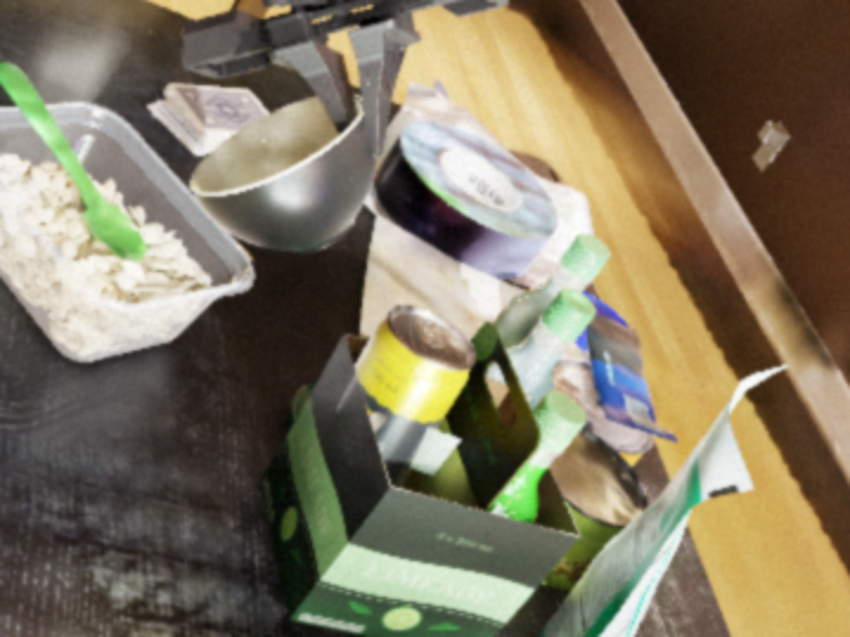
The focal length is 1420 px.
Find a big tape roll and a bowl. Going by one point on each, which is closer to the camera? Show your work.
Big tape roll: at (462, 219), depth ≈ 113.2 cm
Bowl: at (297, 148), depth ≈ 88.8 cm
Comparison: 88.8 < 113.2
Answer: bowl
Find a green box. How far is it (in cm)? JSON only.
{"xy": [394, 590], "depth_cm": 75.5}
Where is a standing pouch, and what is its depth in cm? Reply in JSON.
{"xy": [640, 562], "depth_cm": 73.6}
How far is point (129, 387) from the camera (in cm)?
84.9
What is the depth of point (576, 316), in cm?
83.2
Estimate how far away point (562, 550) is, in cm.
75.4
